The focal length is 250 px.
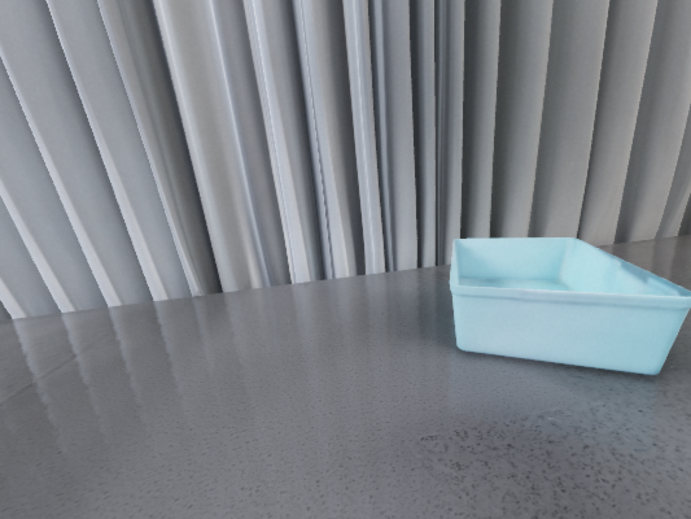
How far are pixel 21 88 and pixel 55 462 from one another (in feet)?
2.265

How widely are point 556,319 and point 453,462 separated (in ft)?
0.668

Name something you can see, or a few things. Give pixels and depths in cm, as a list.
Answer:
- light blue box [550,322]: 28.6 cm

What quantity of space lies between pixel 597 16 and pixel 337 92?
66.1cm

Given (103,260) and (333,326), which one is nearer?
(333,326)

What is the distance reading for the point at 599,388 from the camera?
0.258 m

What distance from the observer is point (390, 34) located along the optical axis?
57.6 cm

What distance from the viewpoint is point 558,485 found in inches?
7.17

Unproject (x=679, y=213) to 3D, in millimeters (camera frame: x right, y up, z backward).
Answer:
(1118, 153, -750)

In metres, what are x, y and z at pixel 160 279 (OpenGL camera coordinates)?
(-0.469, -0.052, -0.693)

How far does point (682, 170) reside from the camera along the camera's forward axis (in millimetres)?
716

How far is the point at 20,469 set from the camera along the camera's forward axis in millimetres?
270

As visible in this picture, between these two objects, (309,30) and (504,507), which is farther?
(309,30)

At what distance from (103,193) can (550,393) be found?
96.7 cm

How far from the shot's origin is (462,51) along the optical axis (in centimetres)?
57.7

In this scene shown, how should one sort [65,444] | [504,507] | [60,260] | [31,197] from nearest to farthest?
[504,507]
[65,444]
[31,197]
[60,260]

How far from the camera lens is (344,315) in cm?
49.5

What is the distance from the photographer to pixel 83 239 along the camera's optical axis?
2.089 ft
